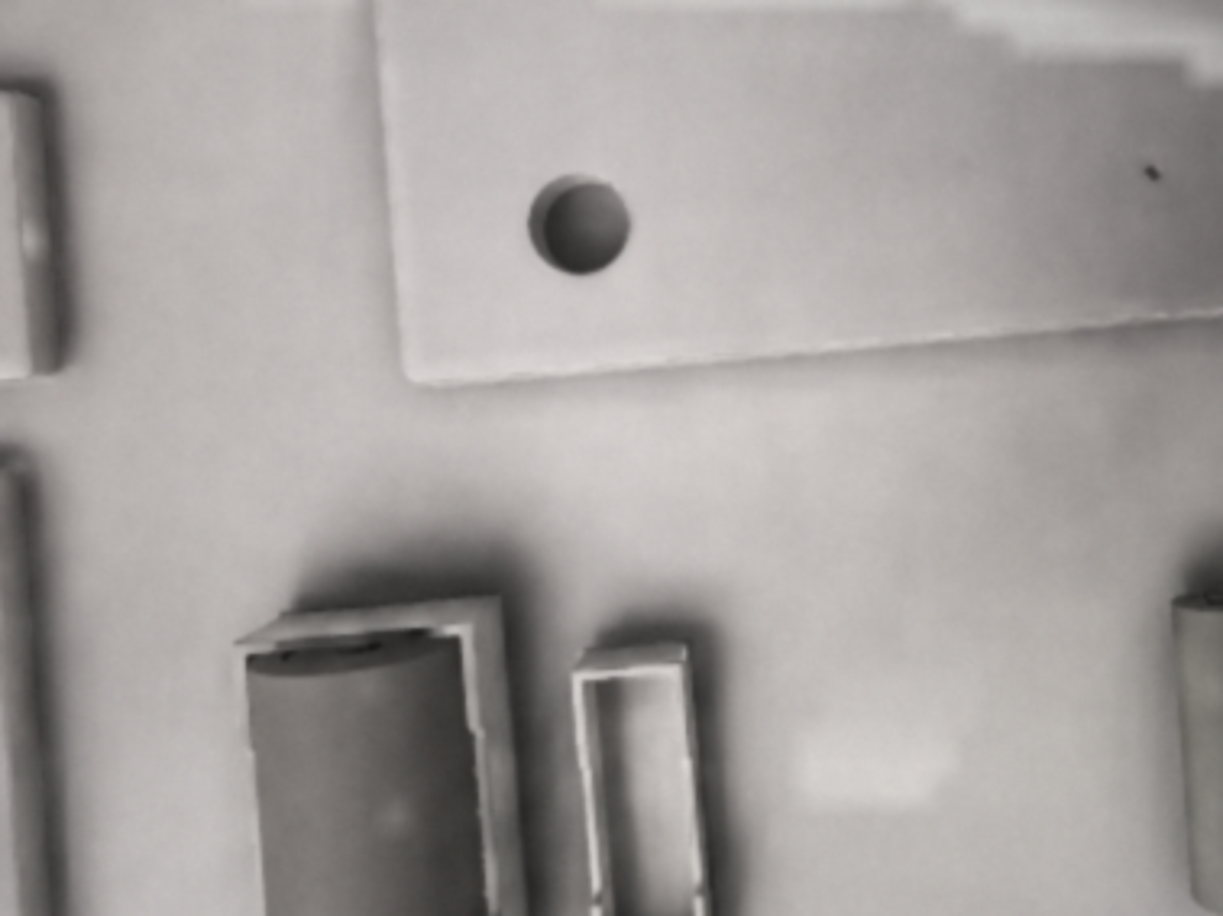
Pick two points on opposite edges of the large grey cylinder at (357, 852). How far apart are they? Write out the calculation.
Real span ≈ 3.2 cm
Opposite edges: (262, 860), (478, 844)
Span in pixels = sqrt((478 - 262)^2 + (860 - 844)^2) = 217 px
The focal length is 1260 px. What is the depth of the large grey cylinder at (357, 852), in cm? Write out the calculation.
Distance = focal length * real span / span in pixels = 1260 * 3.2 / 217 = 18.6 cm
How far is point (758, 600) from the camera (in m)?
0.221
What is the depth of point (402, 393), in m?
0.222
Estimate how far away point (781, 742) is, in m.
0.220
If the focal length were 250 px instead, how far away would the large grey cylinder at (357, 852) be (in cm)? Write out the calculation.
Distance = focal length * real span / span in pixels = 250 * 3.2 / 217 = 3.7 cm
